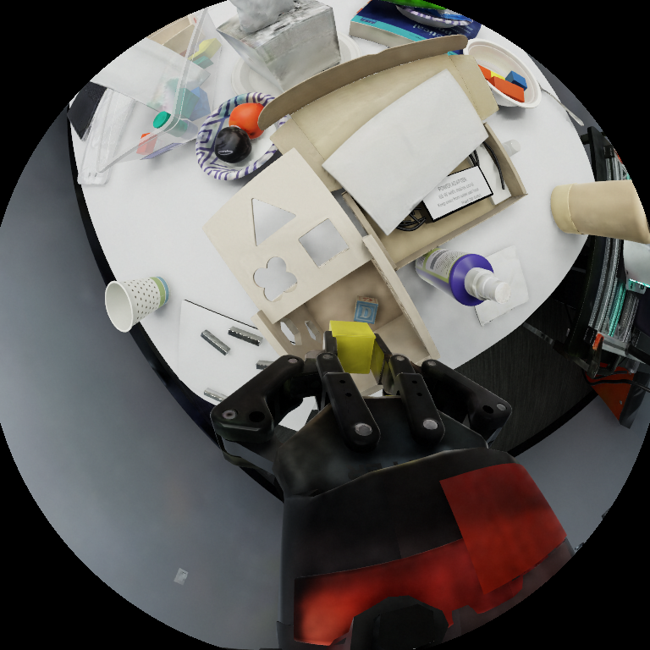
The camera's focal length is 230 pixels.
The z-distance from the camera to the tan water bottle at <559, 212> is 8.7 in.
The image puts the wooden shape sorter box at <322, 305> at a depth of 14.0 in.
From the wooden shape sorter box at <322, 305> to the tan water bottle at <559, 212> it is 18.2 in.
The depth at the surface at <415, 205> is 10.0 in.
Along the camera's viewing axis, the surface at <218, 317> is 15.2 in out.
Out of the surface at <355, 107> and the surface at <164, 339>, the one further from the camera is the surface at <164, 339>.
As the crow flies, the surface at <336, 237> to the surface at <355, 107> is 7.3 in.
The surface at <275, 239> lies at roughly 8.2 in from the camera.
